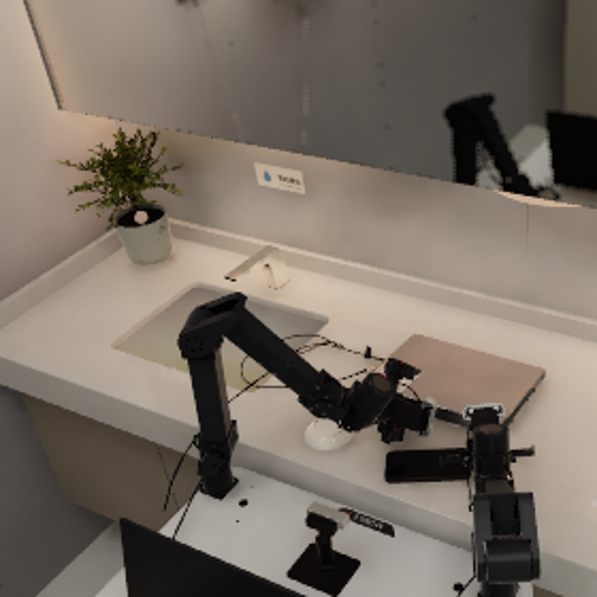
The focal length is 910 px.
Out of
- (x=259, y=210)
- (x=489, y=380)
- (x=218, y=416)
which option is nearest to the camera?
(x=218, y=416)

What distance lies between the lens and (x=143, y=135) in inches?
97.79

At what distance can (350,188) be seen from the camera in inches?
84.68

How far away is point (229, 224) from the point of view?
2.476 m

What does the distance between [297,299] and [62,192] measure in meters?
0.667

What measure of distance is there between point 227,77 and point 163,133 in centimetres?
48.8

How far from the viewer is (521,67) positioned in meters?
1.559

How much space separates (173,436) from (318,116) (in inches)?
29.13

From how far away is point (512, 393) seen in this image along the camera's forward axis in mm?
1792

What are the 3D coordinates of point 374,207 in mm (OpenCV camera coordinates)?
(181, -211, 2139)

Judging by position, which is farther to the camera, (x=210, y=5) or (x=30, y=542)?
(x=30, y=542)

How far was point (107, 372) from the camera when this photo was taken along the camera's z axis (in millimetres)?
2132

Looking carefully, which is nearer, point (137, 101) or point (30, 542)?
point (137, 101)

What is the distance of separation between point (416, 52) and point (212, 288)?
3.082ft

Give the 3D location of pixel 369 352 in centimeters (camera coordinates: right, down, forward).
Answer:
(16.2, 12.2, 203.1)

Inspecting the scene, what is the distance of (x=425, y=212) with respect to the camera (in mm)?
2053

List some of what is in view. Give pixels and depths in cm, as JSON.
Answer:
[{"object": "potted plant", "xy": [143, 244], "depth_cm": 245.7}]

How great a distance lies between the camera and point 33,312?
7.858 feet
